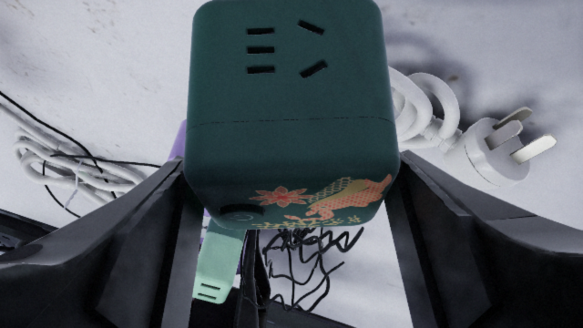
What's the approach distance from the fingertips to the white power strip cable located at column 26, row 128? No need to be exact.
about 18 centimetres
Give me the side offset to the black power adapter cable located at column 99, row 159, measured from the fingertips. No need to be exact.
16 centimetres left
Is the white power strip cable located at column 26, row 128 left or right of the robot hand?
left
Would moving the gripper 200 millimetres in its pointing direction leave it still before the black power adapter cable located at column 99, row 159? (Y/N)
N
